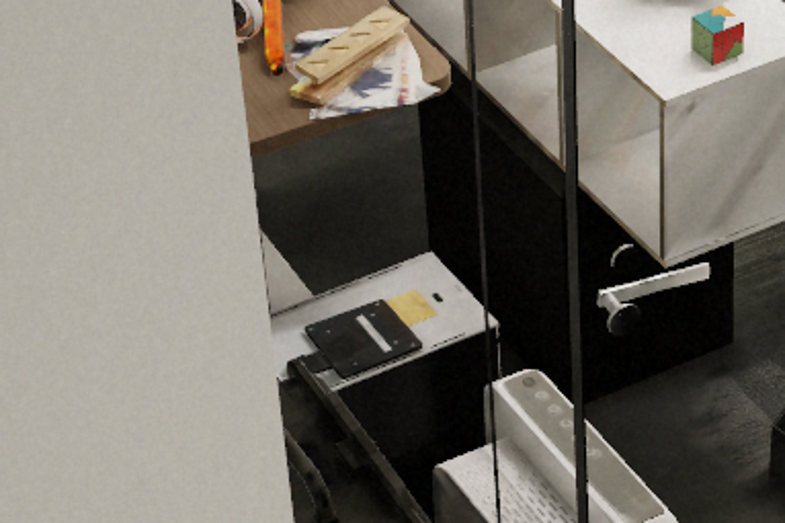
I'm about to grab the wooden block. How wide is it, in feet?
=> 0.2
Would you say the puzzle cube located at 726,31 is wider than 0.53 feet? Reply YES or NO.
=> NO.
